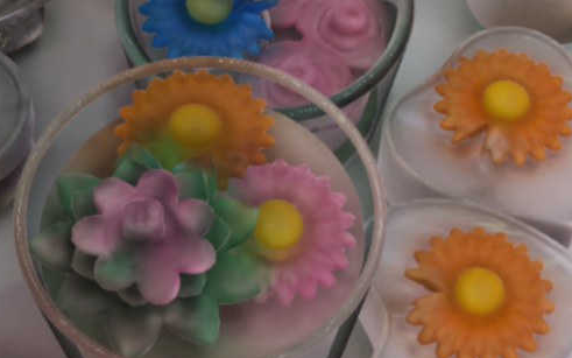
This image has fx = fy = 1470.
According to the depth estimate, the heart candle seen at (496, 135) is 11.2 inches from the camera.
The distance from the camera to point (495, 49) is 11.8 inches.
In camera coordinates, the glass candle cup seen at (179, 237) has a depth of 8.2 inches.
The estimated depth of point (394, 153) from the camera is 11.2 inches.
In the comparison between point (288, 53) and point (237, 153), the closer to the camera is point (237, 153).
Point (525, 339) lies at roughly 10.3 inches from the camera.
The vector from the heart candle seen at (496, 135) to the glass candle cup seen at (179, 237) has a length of 3.8 inches.
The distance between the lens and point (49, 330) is 11.2 inches.
